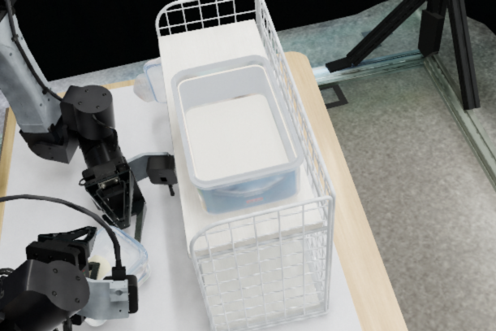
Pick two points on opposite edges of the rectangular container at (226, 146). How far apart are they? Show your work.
True size ≈ 12.2 cm
Opposite edges: (183, 146), (292, 122)
Size in pixels = √((292 − 183)² + (146 − 122)²) = 112 px
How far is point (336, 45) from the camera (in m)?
2.079
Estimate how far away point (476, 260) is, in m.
1.490
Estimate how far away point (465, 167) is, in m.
1.680
